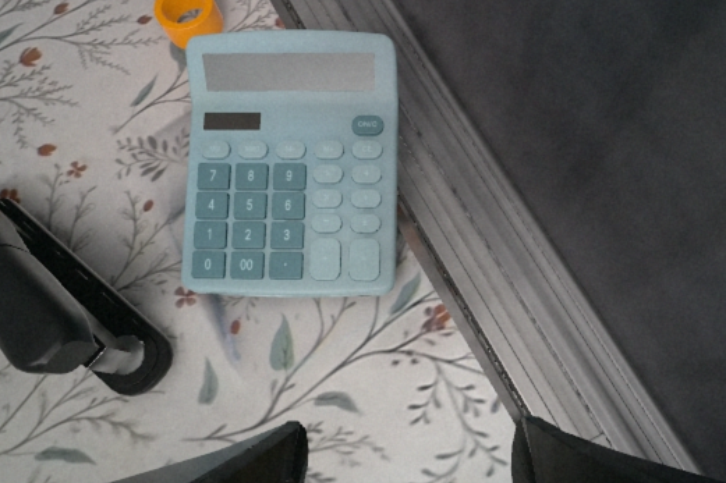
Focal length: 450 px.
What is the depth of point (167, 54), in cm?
30.2
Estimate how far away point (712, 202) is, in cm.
15.7
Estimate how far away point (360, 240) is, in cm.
24.8
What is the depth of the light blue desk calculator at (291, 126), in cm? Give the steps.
True size ≈ 14.9 cm
Endpoints: (288, 297), (293, 29)
Apparent size = sqrt((293 - 288)^2 + (297 - 29)^2) = 268 px
Distance = focal length * true size / apparent size = 450 * 14.9 / 268 = 25.0 cm
